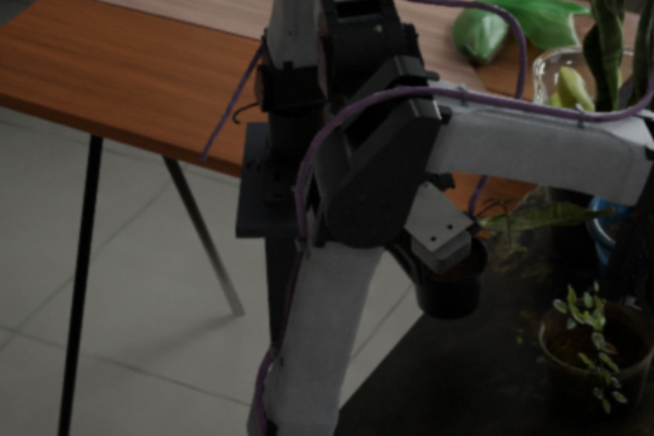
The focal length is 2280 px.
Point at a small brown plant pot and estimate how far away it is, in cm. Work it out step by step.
Pixel: (620, 344)
Opposite edges: (536, 340), (646, 376)
Size in the image = sqrt((646 - 536)**2 + (376 - 340)**2) = 116 px
True size ~ 10.6 cm
Depth = focal length * true size / size in the image = 2280 * 10.6 / 116 = 208.3 cm
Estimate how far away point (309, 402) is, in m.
1.822
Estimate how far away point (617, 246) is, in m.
1.938
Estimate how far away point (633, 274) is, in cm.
190.6
